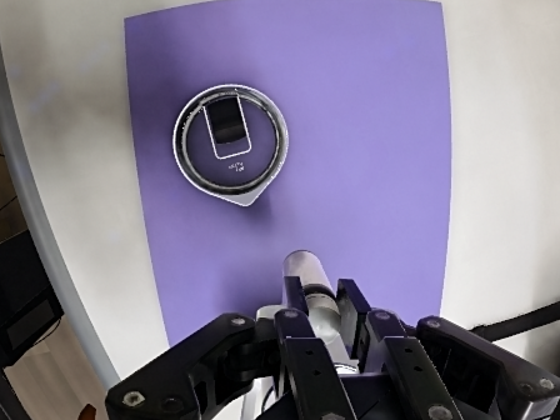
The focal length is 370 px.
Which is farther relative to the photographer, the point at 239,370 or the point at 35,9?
the point at 35,9

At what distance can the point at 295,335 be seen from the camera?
0.353 feet

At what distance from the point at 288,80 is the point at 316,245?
0.443ft

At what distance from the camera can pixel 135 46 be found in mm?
262

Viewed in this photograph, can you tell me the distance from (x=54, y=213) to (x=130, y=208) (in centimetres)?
7.7

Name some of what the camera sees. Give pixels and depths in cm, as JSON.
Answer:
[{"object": "thermos cup lid", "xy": [231, 144], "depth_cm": 27.8}]

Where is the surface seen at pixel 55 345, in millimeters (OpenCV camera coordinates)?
(-814, 463, 1093)

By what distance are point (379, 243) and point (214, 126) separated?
164 millimetres

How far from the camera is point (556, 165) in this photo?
30.0cm

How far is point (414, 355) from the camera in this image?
92 millimetres

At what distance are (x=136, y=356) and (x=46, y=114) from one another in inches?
9.61

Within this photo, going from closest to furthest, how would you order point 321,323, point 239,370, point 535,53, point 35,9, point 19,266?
point 239,370
point 321,323
point 35,9
point 535,53
point 19,266

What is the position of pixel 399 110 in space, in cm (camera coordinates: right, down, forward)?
(9.6, -8.2, 28.3)

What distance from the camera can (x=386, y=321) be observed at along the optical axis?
0.120 meters

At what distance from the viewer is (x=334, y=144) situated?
287 mm

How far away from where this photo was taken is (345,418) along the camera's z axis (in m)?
0.068

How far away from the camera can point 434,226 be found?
0.304 metres

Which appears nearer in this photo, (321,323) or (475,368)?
(475,368)
